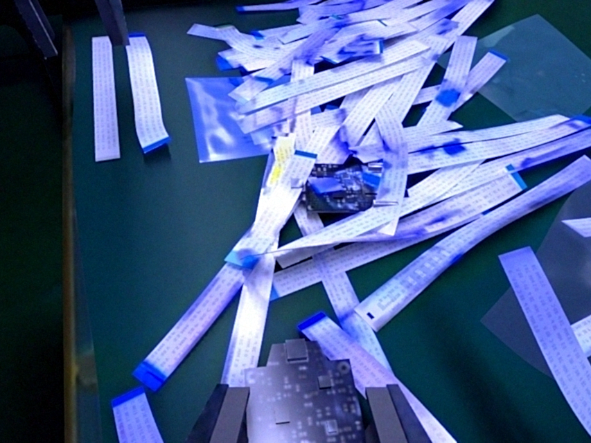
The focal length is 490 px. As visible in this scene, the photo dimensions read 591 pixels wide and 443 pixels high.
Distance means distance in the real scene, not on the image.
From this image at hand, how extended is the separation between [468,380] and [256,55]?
0.975ft

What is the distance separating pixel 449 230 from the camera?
0.941 ft

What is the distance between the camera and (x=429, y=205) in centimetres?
30.0

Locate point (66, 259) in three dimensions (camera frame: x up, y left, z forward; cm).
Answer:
(-2.0, 12.3, 26.5)

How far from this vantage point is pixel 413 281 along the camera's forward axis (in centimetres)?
26.0

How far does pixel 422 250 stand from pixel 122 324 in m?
0.164

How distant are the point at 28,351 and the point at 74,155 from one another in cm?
99.8

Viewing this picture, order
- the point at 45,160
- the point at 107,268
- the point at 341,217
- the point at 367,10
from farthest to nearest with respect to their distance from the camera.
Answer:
the point at 45,160 → the point at 367,10 → the point at 341,217 → the point at 107,268

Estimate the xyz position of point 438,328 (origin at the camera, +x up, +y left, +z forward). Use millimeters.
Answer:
(-54, -72, 243)

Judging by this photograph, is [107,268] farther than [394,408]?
Yes

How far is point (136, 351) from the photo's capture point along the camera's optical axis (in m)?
0.230

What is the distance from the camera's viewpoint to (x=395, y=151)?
30.8 centimetres

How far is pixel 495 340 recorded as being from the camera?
0.240m

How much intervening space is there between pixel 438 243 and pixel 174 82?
0.770 ft

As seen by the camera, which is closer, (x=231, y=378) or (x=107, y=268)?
(x=231, y=378)

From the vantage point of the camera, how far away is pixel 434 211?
0.290 m

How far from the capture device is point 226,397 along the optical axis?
6.46 inches
